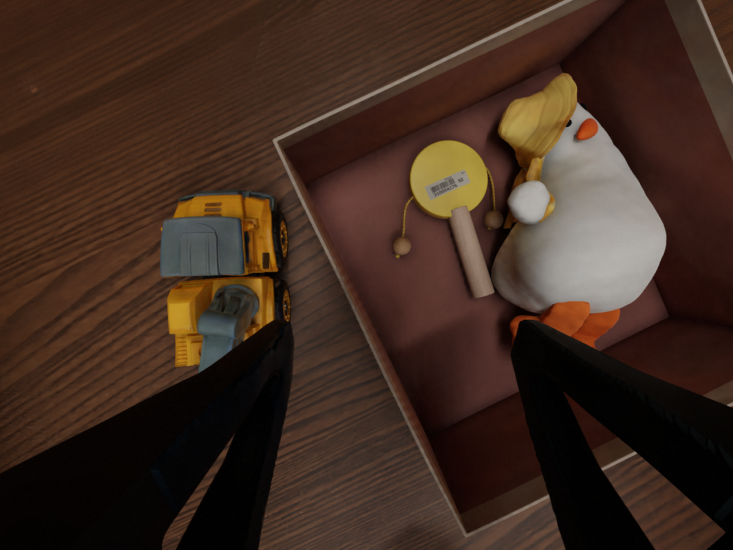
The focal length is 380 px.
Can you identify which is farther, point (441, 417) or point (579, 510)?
point (441, 417)

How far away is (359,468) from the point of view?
0.254 meters

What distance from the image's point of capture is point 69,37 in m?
0.236

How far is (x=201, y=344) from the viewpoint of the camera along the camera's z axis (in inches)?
7.37

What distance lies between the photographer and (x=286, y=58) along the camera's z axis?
242mm

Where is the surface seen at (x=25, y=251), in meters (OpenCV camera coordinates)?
(-0.218, -0.015, 0.240)

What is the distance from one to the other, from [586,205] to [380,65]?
0.509 ft

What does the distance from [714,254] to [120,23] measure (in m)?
0.374

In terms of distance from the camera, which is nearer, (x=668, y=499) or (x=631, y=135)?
(x=631, y=135)

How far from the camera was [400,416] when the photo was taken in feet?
0.834

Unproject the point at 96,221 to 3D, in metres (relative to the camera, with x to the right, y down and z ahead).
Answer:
(-0.173, -0.034, 0.241)

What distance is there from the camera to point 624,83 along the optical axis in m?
0.207

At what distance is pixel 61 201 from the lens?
0.240 meters

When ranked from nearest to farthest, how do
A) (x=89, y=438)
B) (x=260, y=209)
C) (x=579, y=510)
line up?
(x=89, y=438) < (x=579, y=510) < (x=260, y=209)

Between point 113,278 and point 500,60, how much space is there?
0.260m

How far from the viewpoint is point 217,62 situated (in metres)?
0.240

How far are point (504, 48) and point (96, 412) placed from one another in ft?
1.040
